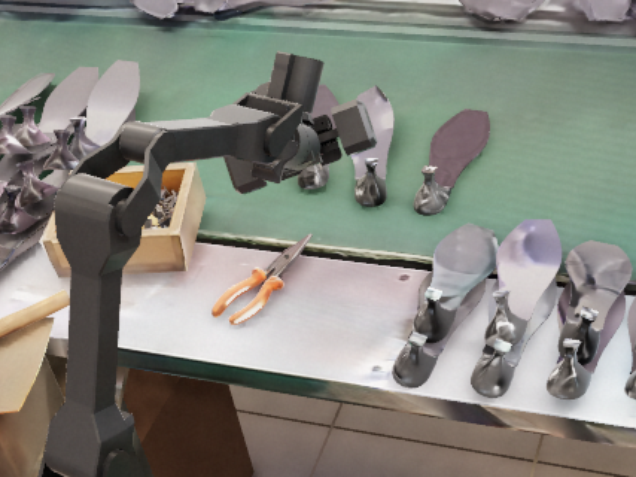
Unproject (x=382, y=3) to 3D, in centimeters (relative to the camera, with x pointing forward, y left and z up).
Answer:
(208.1, -10.4, 38.2)

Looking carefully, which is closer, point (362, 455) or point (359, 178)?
point (359, 178)

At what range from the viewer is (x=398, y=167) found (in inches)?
70.36

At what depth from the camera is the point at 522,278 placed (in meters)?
1.540

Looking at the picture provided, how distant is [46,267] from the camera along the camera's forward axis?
171.4 centimetres

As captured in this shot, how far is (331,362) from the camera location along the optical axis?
150.2cm

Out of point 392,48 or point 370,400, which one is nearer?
point 370,400

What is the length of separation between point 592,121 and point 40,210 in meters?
0.785

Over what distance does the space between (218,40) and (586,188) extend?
717 mm

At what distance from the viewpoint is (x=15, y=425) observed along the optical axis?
1554 millimetres

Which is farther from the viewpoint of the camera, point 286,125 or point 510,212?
point 510,212

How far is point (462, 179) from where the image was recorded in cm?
174.6

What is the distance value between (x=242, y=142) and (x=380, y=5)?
0.780 m

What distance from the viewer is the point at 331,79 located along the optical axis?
1974 mm

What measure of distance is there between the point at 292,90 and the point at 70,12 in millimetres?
904

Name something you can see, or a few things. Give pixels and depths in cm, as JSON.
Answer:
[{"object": "grey heeled sole", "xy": [499, 364], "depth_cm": 141.3}]

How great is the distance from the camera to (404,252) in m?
1.654

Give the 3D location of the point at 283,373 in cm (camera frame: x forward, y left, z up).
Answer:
(150.2, 4.0, -15.9)
